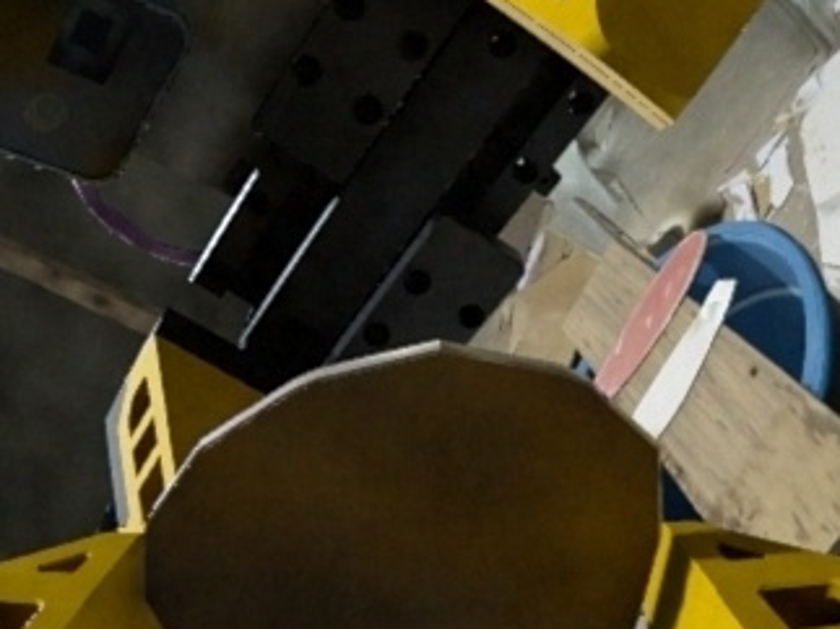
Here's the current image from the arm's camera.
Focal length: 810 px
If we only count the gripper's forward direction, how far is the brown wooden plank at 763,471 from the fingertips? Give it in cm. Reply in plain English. The remaining forward travel before the fingers are even with the brown wooden plank at 763,471 is 26.3 cm.
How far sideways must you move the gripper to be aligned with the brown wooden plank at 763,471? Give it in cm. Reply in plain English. Compared with the fingertips, the brown wooden plank at 763,471 sits off to the side by 20.1 cm to the right.
